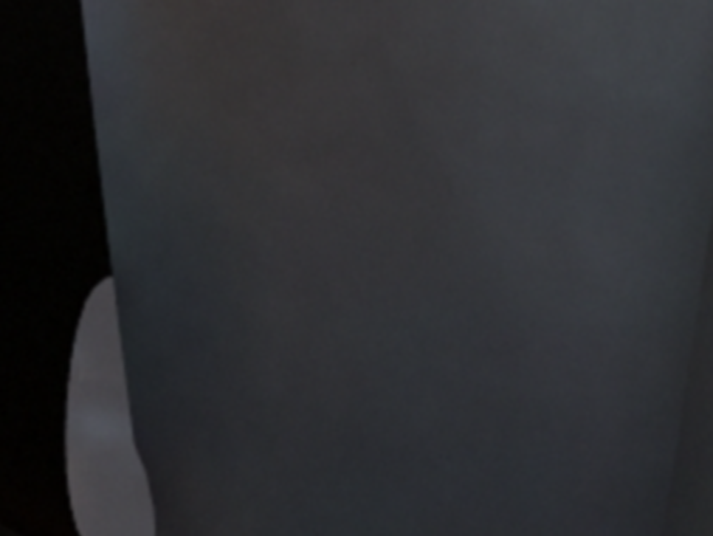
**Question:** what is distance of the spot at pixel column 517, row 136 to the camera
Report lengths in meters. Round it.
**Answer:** 0.04

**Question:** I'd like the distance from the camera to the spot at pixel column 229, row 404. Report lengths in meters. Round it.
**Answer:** 0.05

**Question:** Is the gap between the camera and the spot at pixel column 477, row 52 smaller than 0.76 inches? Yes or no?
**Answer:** no

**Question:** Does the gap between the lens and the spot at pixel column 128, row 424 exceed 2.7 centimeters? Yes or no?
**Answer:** yes

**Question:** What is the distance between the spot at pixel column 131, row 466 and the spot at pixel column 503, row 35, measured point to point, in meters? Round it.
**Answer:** 0.03

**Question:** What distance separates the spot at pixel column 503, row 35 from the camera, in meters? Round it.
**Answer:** 0.04

